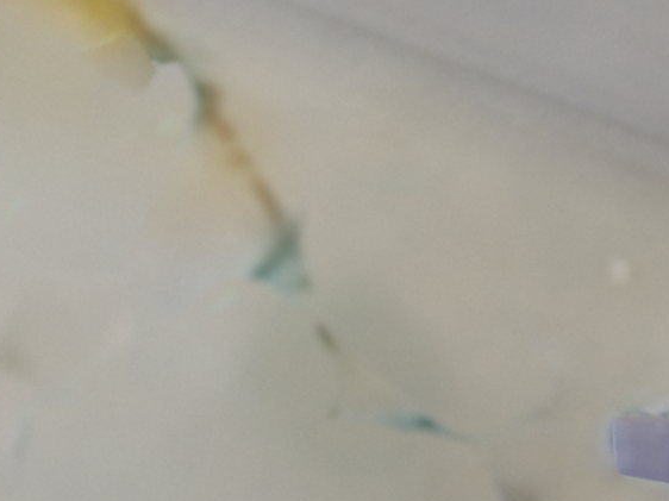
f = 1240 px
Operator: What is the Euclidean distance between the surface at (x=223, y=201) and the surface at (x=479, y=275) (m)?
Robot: The distance is about 0.020 metres.
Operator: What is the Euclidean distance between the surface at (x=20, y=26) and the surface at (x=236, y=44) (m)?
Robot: The distance is about 0.017 metres.
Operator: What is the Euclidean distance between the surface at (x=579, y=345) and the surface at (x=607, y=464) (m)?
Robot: The distance is about 0.010 metres.
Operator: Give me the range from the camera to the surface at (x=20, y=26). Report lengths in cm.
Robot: 9.5 centimetres, roughly.
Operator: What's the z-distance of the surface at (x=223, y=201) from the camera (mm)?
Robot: Somewhere near 96 millimetres.
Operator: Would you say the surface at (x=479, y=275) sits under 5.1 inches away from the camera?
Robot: yes
